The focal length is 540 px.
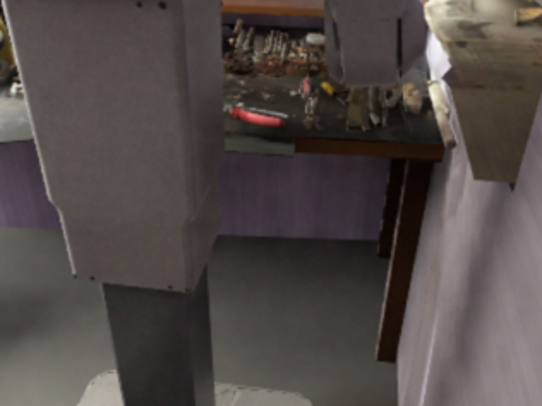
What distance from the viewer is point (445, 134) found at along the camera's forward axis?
39.49 inches

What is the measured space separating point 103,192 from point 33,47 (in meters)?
0.18

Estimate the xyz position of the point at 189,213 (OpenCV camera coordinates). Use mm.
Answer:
(-95, 11, 652)

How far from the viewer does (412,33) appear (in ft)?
1.72

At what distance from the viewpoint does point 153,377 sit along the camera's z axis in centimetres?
86.9

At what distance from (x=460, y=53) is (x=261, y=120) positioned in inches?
15.77

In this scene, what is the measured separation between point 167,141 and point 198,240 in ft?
0.55

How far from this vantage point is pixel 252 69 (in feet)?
4.21

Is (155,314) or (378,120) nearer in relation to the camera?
(155,314)

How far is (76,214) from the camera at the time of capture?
682 millimetres

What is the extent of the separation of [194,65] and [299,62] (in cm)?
72.9

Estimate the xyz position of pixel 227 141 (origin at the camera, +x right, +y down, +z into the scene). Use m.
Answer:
(-0.081, -0.118, 1.023)

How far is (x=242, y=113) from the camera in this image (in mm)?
1067

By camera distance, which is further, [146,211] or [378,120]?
[378,120]

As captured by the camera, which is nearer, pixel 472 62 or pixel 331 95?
pixel 472 62

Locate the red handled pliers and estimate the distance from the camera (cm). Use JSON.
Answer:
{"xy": [270, 122], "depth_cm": 104.6}

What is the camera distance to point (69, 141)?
621mm

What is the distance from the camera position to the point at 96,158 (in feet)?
2.06
